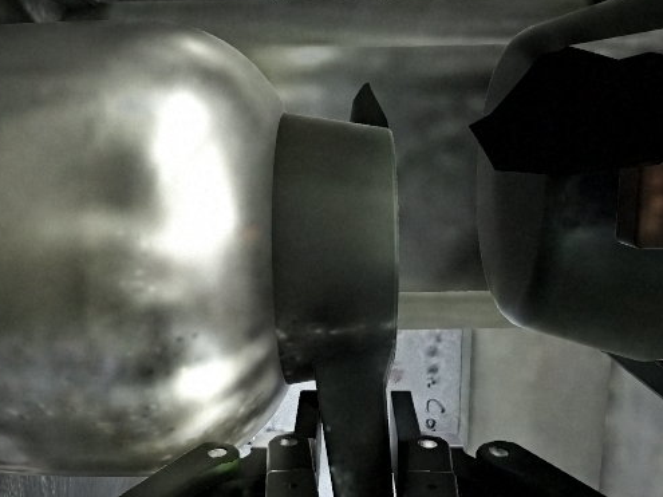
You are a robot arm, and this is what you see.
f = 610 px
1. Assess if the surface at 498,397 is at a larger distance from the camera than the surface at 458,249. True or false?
True
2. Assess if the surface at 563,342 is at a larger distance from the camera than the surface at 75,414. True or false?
True
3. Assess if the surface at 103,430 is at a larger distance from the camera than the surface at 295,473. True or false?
True
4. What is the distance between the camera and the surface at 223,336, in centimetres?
About 16.9 cm.
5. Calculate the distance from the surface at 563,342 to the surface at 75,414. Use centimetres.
They're about 65.2 cm apart.
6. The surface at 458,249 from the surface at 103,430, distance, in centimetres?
Around 25.2 cm.
